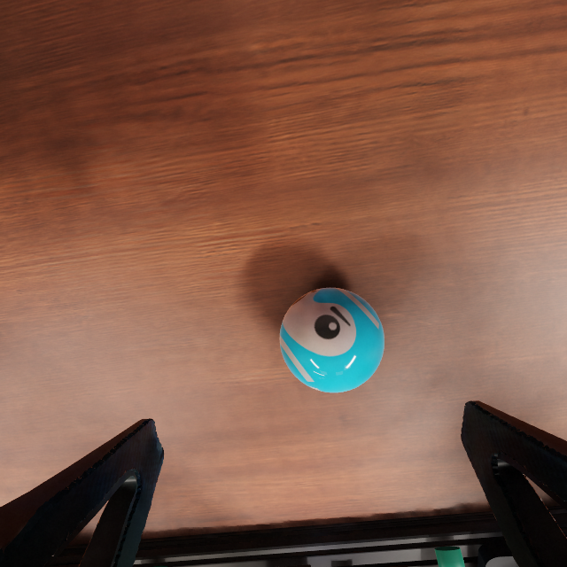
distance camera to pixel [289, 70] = 6.5 inches
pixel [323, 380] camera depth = 6.1 inches
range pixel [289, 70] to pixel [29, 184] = 6.7 inches
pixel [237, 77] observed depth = 6.6 inches
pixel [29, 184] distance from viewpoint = 7.4 inches
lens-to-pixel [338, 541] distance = 9.6 inches
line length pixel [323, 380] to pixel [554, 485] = 4.0 inches
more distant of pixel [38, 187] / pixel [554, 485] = Pixel [38, 187]
